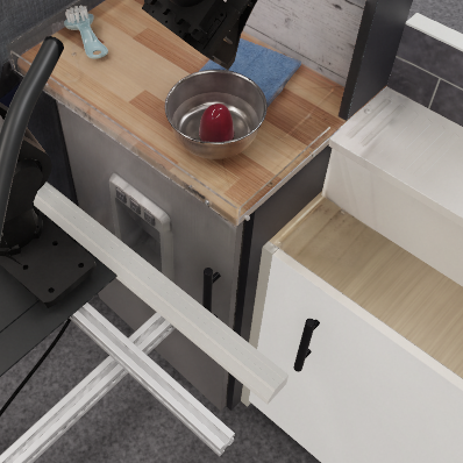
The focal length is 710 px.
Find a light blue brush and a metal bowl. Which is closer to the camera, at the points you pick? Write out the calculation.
Light blue brush: at (83, 22), depth ≈ 94.8 cm
Metal bowl: at (211, 84), depth ≈ 85.3 cm
Comparison: 85.3 < 94.8
Closer: metal bowl
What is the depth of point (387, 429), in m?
0.931
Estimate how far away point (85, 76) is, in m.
0.914
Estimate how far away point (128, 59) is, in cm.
92.9
